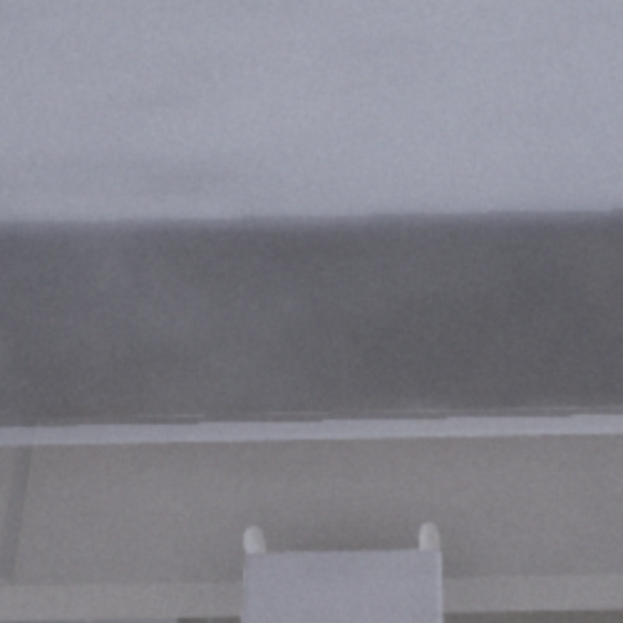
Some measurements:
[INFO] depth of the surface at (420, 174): 70 millimeters
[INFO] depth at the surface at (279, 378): 81 millimeters
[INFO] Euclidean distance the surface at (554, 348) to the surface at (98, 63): 28 millimeters
